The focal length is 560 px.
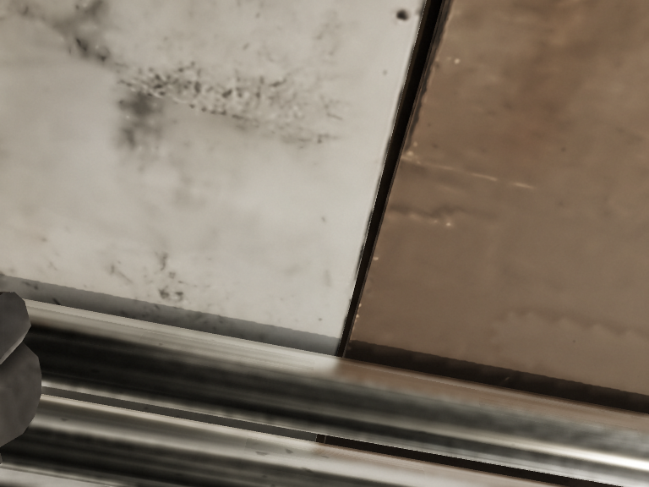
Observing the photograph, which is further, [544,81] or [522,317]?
[522,317]

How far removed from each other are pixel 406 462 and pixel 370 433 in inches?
2.79

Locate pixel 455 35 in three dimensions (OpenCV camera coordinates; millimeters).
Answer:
(77, -122, 328)

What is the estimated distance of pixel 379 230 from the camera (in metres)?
0.38

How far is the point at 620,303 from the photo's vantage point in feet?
1.29

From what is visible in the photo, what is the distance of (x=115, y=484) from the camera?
1.280 feet

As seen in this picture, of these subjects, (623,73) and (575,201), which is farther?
(575,201)

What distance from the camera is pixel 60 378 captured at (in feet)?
1.16

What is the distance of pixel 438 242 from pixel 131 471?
26.1 cm

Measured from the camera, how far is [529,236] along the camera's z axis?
0.38m

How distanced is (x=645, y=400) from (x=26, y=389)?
46.3 centimetres

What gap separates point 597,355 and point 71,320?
14.46 inches

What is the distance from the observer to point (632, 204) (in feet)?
1.20

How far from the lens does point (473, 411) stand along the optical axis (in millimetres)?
374

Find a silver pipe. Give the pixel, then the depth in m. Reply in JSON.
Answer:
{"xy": [483, 433], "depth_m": 0.371}

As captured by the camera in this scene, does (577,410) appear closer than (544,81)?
No

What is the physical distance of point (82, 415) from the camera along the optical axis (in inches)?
15.49

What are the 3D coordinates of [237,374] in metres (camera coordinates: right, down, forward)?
(-0.056, 0.084, 0.361)
